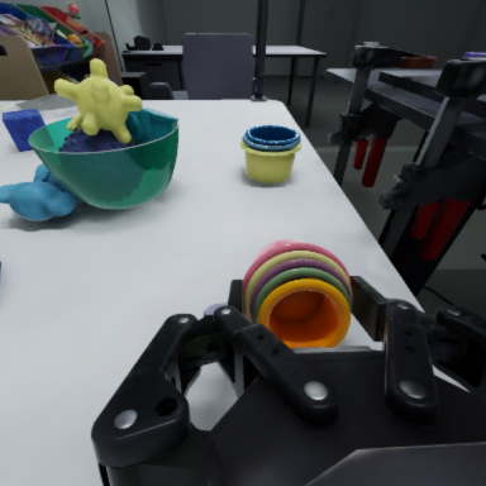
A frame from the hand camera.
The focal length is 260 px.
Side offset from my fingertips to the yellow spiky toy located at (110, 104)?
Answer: 16.0 centimeters to the left.
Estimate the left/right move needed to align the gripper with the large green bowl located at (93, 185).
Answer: 18.0 centimeters to the left.
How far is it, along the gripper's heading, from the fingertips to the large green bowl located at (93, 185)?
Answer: 10.5 centimeters.
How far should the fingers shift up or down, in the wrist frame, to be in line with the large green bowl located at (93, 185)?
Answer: 6.1 centimeters up.
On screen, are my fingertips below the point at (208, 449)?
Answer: No.
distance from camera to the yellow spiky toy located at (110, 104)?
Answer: 25.0 centimeters.
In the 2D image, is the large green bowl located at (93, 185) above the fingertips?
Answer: Yes.
